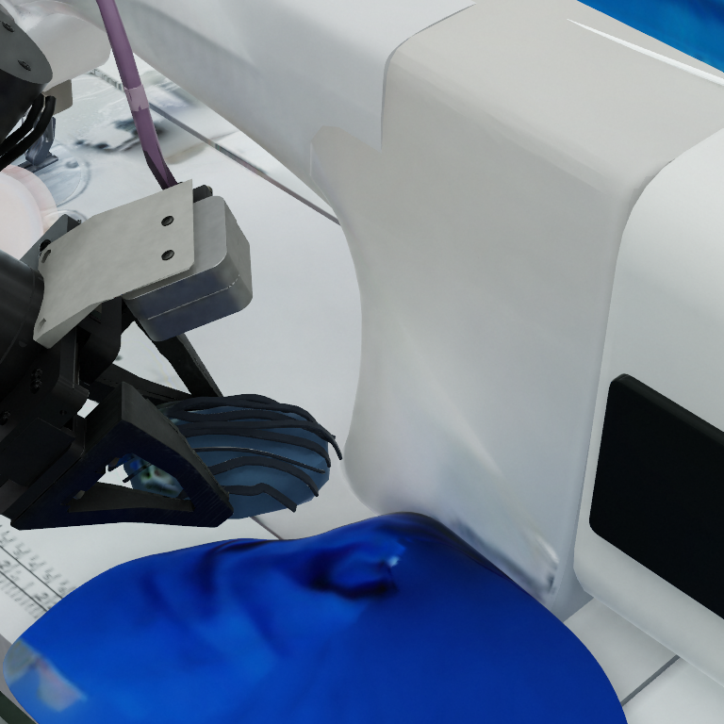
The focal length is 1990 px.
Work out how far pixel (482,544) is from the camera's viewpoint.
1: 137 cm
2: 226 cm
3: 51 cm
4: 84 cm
4
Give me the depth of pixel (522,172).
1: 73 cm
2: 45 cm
1
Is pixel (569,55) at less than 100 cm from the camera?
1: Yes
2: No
1
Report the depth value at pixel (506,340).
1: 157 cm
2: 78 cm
2
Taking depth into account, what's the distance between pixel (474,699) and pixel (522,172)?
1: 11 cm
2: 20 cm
2
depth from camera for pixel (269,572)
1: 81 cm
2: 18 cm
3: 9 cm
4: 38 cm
1
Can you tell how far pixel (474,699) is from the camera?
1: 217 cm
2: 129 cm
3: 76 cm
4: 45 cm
3
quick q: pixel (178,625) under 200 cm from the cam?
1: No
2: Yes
2
